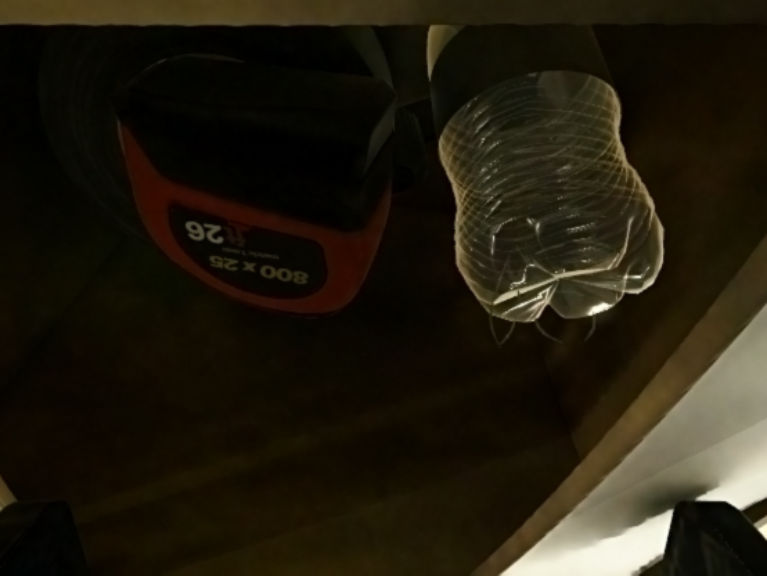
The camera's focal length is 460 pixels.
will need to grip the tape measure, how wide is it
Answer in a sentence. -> The span of the tape measure from edge to edge is 7.8 centimeters.
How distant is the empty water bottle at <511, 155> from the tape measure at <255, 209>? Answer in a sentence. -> The estimated distance from the empty water bottle at <511, 155> to the tape measure at <255, 209> is 7.6 centimeters.
